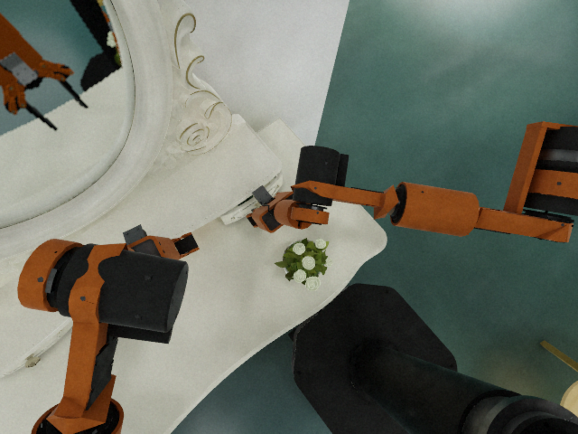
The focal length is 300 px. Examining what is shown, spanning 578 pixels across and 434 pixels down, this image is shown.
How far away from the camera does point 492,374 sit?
1365 mm

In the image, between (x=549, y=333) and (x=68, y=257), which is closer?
(x=68, y=257)

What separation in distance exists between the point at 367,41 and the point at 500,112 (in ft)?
3.06

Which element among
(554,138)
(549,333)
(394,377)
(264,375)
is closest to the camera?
(554,138)

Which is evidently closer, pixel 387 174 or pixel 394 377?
pixel 394 377

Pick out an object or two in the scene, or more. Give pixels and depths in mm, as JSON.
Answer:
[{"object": "small green plant", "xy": [307, 253], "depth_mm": 621}]

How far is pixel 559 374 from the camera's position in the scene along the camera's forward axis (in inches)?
54.24

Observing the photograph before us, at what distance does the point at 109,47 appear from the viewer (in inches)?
14.96

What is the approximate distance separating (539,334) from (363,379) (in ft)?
3.72

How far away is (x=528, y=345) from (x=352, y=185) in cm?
112.8

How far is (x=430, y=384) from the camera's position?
0.55 metres

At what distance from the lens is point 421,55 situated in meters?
1.90

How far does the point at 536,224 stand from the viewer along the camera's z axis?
1.208 feet

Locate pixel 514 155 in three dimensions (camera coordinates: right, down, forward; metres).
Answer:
(1.297, -0.353, 1.712)

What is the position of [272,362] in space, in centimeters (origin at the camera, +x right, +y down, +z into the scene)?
(-7.6, 65.4, 134.0)

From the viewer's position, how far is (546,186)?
363 millimetres

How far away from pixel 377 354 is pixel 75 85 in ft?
3.01

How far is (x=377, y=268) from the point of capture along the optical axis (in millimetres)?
1485
